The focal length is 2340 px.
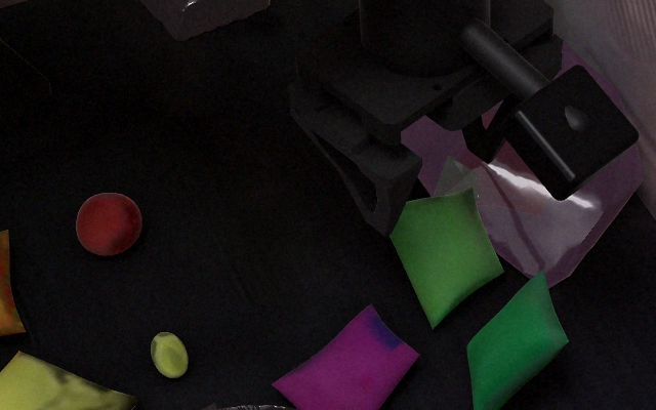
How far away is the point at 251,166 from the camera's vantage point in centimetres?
121.6

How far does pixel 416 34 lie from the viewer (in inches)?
39.02

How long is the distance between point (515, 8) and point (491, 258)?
0.494 feet

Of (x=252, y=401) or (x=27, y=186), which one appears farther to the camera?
(x=27, y=186)

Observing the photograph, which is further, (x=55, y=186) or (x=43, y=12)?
(x=43, y=12)

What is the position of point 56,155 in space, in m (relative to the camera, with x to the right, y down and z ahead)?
(-0.142, -0.026, 1.228)

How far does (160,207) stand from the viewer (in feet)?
3.934

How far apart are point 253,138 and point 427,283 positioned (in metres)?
0.157

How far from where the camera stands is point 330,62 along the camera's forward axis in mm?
1019

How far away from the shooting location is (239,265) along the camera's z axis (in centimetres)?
116.9

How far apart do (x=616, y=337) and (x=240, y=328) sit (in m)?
0.182

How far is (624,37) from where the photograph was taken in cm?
115.7

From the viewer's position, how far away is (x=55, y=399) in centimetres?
109.2

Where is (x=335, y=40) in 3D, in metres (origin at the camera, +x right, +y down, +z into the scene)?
(0.003, -0.072, 1.028)

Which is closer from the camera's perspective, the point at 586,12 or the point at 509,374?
the point at 509,374

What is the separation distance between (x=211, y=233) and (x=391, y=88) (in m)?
0.209

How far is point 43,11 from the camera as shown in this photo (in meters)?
1.305
